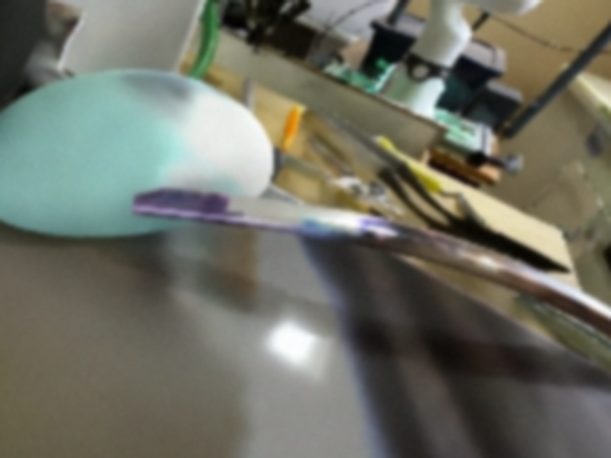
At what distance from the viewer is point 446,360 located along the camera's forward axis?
0.14 m

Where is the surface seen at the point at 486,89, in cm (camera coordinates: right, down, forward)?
(49.1, -44.2, 146.6)

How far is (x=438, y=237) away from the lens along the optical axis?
0.440 feet

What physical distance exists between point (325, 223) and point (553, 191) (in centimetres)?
188.3

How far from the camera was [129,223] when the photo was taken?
10.7 cm

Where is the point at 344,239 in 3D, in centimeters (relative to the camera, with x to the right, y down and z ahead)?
(0.7, 0.2, 12.1)

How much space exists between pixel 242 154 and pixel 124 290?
0.06 m

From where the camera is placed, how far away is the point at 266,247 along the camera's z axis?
13.6cm

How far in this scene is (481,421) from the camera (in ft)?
0.42

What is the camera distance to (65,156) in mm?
91

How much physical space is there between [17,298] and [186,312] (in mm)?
42

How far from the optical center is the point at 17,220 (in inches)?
3.52

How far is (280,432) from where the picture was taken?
0.309ft

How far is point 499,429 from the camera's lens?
0.13 meters

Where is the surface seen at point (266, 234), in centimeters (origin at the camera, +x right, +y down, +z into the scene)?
(-1.7, 0.1, 14.1)

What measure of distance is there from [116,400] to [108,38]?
30.3cm

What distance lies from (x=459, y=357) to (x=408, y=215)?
16.60 inches
